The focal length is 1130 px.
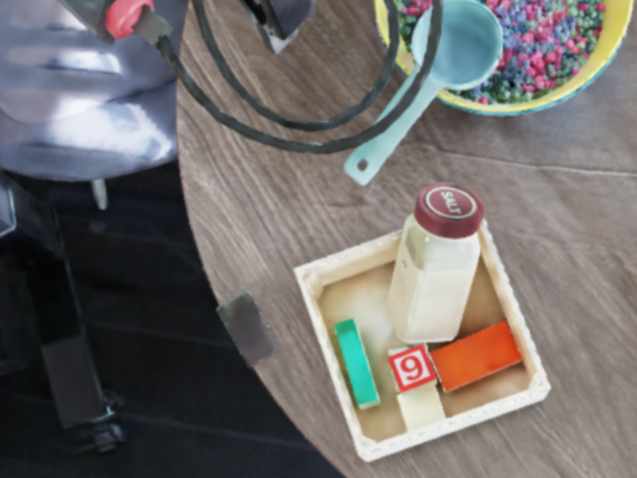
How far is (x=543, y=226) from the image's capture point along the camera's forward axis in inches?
31.69

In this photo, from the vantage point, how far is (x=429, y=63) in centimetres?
50.7

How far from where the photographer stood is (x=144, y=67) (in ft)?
5.249

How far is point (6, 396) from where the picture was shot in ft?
6.162

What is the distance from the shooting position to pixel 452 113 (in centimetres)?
83.4

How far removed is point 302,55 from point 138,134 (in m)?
0.718

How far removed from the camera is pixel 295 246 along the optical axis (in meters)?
0.823

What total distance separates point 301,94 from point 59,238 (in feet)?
3.529

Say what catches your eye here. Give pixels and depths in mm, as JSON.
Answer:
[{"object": "spice jar", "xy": [427, 286], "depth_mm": 725}, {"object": "green block", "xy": [368, 399], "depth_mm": 753}]

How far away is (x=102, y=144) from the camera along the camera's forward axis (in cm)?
154.0

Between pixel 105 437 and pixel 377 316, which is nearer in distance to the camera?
pixel 377 316

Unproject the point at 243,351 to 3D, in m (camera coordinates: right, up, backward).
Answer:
(-0.054, -0.080, -0.805)

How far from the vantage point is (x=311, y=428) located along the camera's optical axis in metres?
0.788

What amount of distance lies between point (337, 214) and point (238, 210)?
74 mm

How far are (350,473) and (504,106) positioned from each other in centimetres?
27.1

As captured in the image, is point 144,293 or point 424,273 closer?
point 424,273

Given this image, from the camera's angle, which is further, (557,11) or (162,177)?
(162,177)

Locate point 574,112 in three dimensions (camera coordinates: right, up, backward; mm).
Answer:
(186, 92, -823)
